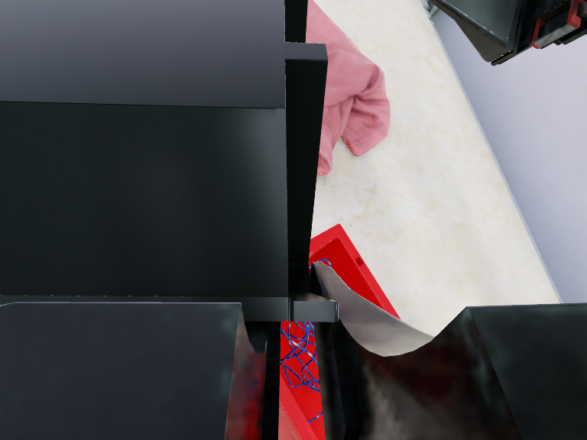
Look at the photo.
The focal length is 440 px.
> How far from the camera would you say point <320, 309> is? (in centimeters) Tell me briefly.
From where the picture was taken, point <320, 309> is about 8.2cm away.
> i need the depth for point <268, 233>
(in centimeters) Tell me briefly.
Point <268, 233> has a depth from the camera of 8.3cm.
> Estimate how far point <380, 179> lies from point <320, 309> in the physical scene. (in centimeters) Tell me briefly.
Between point <320, 309> and point <380, 179>, the distance is 44.9cm.
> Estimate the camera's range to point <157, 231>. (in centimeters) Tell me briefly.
Point <157, 231> lies at roughly 8.2cm from the camera.
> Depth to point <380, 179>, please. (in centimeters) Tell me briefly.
The distance from the camera to point <380, 179> is 51.6cm.
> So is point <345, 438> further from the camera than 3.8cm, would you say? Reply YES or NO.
YES.
